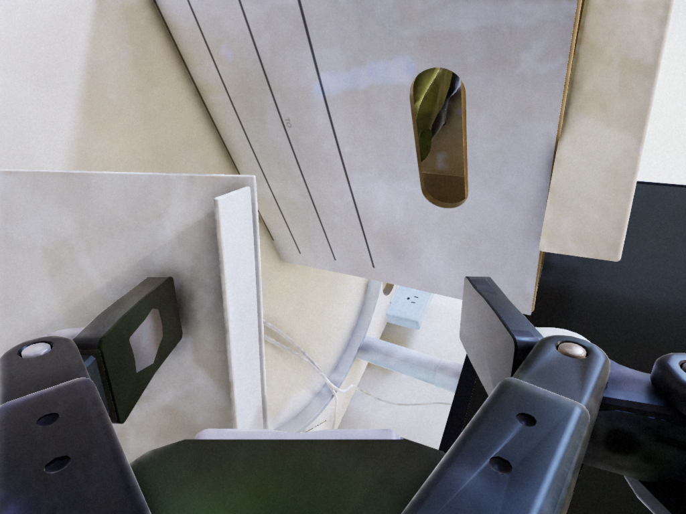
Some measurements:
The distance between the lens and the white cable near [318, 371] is 19.8 in.
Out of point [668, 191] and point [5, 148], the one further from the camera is point [668, 191].
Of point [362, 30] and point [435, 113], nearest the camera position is point [362, 30].
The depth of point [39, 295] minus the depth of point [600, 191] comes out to -3.3 in.
